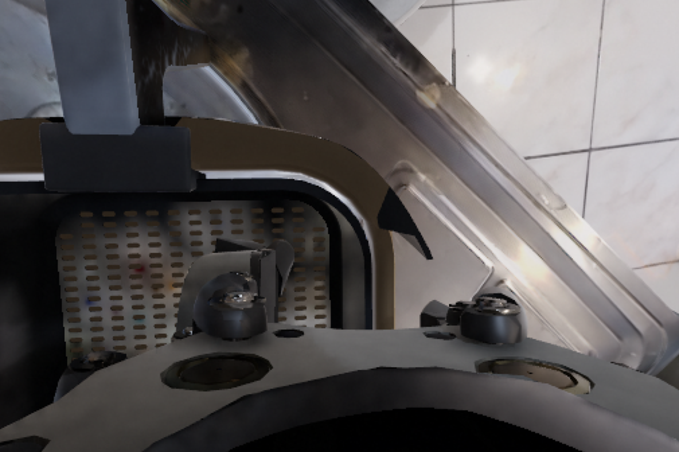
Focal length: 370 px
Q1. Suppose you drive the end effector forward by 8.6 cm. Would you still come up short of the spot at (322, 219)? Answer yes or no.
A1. Yes

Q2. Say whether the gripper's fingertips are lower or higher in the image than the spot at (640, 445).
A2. Higher

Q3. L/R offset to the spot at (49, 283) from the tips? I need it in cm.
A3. Left by 20.3 cm

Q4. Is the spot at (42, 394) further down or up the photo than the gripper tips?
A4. Down

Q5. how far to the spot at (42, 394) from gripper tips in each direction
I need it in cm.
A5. Left by 20.5 cm, down by 7.4 cm, forward by 10.6 cm

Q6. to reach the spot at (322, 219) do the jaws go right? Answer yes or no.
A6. No

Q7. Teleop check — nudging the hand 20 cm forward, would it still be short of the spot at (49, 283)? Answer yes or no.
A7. No

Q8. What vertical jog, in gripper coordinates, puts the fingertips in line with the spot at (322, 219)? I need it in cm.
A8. Up by 4.5 cm

